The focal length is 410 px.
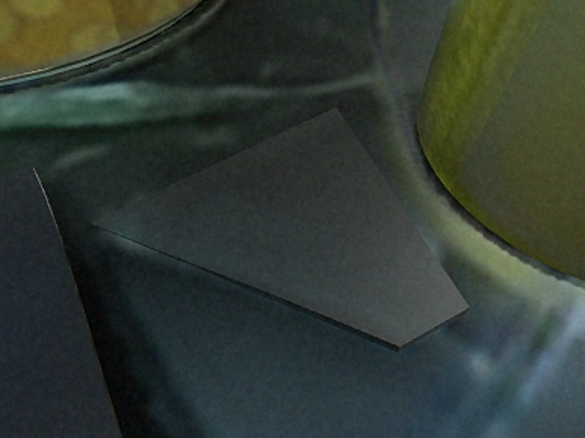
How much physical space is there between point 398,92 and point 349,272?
2.16 inches

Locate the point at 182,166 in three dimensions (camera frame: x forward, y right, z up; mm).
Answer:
(85, -23, 11)

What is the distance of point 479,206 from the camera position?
7.1cm

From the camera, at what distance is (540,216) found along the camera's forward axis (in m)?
0.063

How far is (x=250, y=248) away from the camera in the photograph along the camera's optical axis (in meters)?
0.072

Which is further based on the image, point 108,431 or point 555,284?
point 555,284

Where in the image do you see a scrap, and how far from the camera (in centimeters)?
[365,271], 6.8 centimeters

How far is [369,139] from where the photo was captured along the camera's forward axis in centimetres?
9.1

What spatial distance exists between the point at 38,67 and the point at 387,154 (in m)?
0.083

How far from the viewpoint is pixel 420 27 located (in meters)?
0.119

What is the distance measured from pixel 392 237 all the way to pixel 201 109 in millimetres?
54

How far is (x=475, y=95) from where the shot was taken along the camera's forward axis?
62 millimetres

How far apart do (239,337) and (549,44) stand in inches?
2.29

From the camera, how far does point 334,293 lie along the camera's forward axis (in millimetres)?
66

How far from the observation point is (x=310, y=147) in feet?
0.282

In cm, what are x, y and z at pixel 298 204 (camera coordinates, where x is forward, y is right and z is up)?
(7.7, 0.1, 0.3)

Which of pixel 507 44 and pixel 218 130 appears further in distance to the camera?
pixel 218 130
